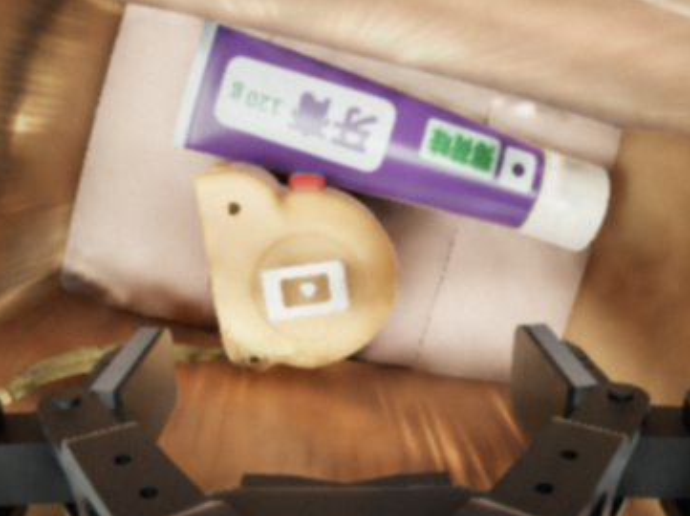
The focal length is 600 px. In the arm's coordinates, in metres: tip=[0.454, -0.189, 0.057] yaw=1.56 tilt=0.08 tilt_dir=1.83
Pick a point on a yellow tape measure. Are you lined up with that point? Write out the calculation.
Yellow tape measure: pixel (291, 258)
Spot straight below the gripper: (330, 295)
Offset right in the image ≈ -0.013 m
Offset up in the image ≈ 0.013 m
Image right, in the arm's axes = (cos(yaw), sin(yaw)) = (cos(1.56), sin(1.56)) = (0.011, 1.000)
Image up, in the arm's axes = (-sin(yaw), cos(yaw)) = (-1.000, 0.011)
Move = offset right * image right + offset up * image up = -0.013 * (0.011, 1.000) + 0.013 * (-1.000, 0.011) = (-0.013, -0.013) m
Goal = tip + move = (0.454, -0.189) + (-0.013, -0.013) = (0.441, -0.202) m
Distance to move = sqrt((-0.013)^2 + (-0.013)^2) = 0.018 m
Lined up (within 0.02 m)? 0.018 < 0.02, so yes
